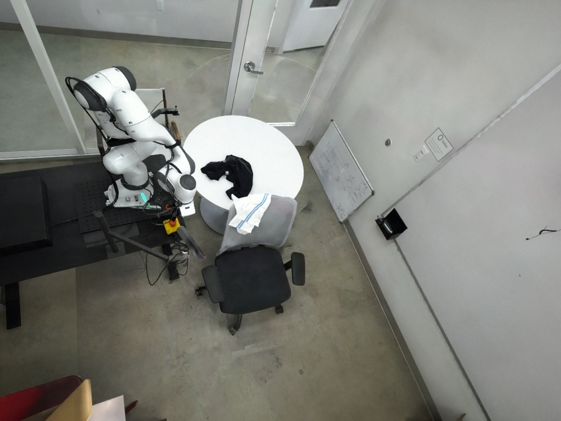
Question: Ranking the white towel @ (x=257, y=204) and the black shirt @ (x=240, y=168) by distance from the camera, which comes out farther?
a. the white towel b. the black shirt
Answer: b.

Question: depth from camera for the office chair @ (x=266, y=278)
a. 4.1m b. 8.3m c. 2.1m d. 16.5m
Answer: c.

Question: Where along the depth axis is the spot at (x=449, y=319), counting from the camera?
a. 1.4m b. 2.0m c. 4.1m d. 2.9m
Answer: b.

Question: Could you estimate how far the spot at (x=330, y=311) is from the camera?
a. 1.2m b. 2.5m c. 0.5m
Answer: b.

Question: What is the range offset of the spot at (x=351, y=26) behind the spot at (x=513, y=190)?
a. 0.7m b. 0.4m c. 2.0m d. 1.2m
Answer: a.

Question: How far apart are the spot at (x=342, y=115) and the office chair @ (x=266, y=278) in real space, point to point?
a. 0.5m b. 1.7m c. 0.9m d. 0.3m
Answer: b.

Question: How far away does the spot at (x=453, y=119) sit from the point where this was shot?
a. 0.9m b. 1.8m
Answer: b.

